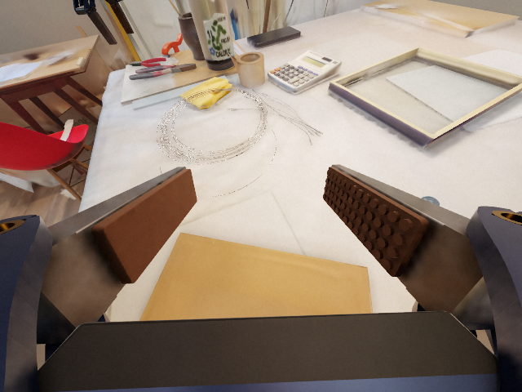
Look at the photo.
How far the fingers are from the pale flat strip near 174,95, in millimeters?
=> 422 mm
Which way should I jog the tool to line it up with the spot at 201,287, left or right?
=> left
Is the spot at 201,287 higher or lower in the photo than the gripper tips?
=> lower
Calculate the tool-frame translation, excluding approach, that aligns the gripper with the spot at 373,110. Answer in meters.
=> 0.208 m to the right; 0.053 m up
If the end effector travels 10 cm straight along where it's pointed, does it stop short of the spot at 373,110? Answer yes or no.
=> yes
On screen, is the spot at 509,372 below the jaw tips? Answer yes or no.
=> yes
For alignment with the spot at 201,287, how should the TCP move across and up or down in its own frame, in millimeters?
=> 61 mm to the left; 122 mm down
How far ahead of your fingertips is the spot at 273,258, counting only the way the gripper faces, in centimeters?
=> 2.7 cm
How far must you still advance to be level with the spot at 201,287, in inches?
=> 0.4 in
